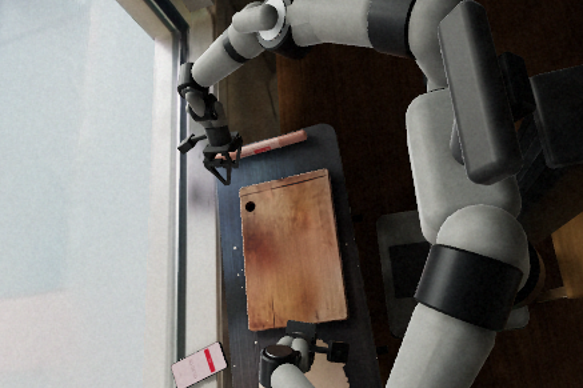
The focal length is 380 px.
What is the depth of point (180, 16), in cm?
128.1
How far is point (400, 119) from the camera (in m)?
1.771
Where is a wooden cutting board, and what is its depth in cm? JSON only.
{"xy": [279, 271], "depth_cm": 100.1}
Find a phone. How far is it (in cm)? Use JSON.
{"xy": [200, 371], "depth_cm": 101.0}
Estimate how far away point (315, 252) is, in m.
0.986
